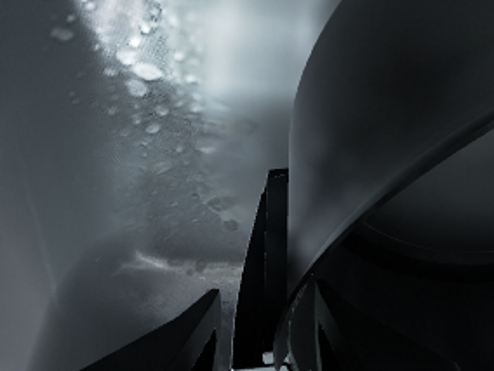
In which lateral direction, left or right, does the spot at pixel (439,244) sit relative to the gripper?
right

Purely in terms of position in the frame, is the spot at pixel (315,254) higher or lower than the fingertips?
higher

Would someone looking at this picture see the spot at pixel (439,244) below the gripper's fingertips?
no

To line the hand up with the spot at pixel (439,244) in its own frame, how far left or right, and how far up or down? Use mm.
97 millimeters to the right and 41 millimeters down

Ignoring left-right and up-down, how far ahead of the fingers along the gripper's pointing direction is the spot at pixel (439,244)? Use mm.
about 108 millimeters

